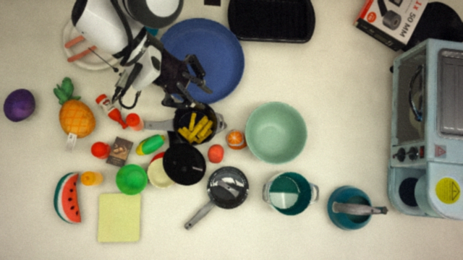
For the log: distance between the light blue toaster oven seen at x=416, y=165 and the toy pineapple seen at x=74, y=118?
Answer:
886 millimetres
The green cup — how wide is it in reality?
Answer:
87 millimetres
Grasp planning: width of the teal pot seen at x=283, y=188?
Answer:
120 millimetres
